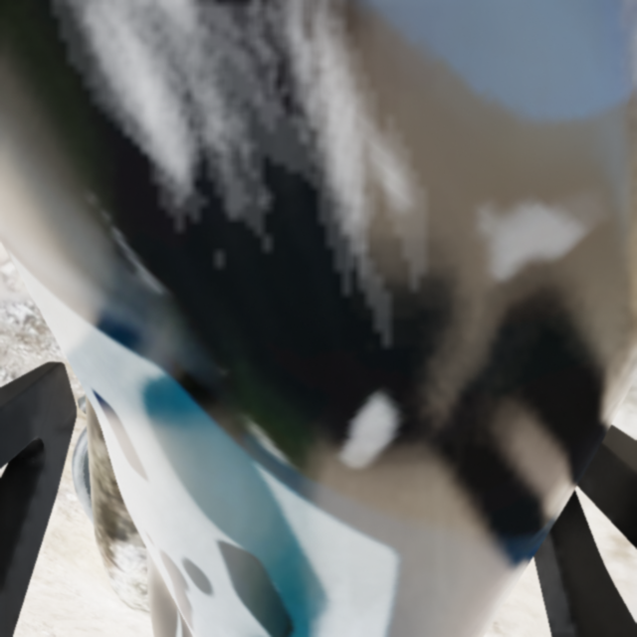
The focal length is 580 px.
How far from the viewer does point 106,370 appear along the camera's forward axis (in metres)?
0.073

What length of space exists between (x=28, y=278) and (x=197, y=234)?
4.3 cm

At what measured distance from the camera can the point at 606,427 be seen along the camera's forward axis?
0.237 feet

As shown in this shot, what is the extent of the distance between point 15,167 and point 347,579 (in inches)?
2.60

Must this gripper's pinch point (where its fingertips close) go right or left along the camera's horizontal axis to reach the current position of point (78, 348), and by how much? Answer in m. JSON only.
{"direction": "left", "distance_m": 0.028}

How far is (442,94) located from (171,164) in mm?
19

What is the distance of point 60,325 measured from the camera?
7.8 cm

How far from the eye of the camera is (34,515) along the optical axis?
0.333ft

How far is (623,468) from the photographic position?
0.080m

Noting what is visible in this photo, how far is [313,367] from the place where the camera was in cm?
5.1

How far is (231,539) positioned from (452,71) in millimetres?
71

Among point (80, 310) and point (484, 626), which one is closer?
point (80, 310)

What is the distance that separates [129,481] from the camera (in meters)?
0.109

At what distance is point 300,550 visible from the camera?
3.07 inches

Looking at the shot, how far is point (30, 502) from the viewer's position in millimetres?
100

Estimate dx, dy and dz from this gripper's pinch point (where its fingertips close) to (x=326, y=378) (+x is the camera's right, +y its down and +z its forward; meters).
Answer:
(0.005, -0.009, -0.065)

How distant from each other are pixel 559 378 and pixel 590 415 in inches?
0.41

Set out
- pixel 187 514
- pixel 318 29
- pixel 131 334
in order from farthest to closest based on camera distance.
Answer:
1. pixel 187 514
2. pixel 131 334
3. pixel 318 29

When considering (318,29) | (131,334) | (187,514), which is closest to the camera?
(318,29)

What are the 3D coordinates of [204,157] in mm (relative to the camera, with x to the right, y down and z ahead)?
(-8, -11, 40)

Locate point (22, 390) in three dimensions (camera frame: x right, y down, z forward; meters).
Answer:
(-0.049, 0.012, 0.096)

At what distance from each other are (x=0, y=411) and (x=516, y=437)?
75 millimetres

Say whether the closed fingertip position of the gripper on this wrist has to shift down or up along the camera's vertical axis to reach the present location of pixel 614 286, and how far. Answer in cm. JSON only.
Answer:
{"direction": "up", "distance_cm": 1.8}

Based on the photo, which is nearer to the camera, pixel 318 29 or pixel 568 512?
pixel 318 29

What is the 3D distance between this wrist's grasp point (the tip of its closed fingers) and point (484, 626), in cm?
5.5

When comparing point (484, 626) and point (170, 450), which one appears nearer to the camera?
point (170, 450)

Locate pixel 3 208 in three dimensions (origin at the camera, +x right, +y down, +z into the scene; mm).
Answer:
(-33, -12, 61)
